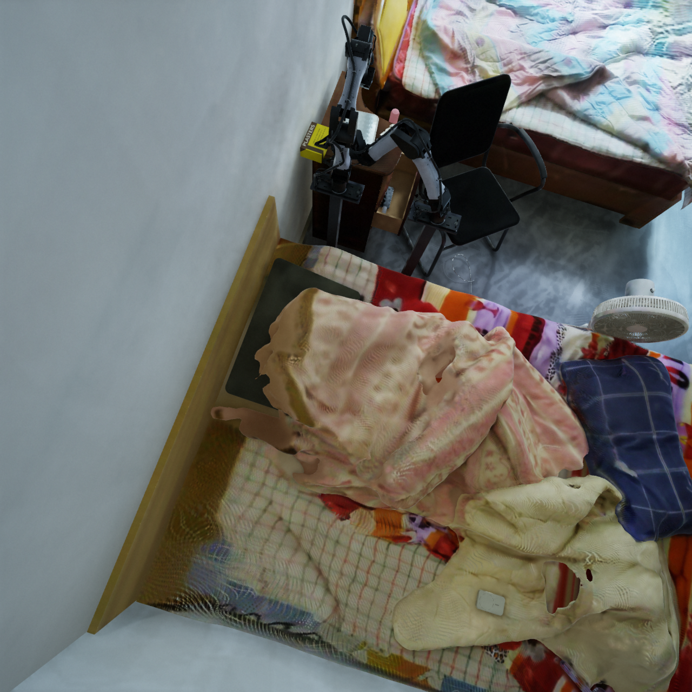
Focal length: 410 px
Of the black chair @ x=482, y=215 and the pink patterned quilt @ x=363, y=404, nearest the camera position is the pink patterned quilt.
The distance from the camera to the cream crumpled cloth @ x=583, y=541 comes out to 1.5 metres.
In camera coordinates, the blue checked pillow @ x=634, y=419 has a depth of 1.7 metres.
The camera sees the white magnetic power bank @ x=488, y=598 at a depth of 1.5 metres.
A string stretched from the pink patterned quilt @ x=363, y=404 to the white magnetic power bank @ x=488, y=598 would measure 0.8 metres.
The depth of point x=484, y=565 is 1.5 metres.
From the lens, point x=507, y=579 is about 1.5 metres away.
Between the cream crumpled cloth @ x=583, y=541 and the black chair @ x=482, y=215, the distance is 1.6 metres.
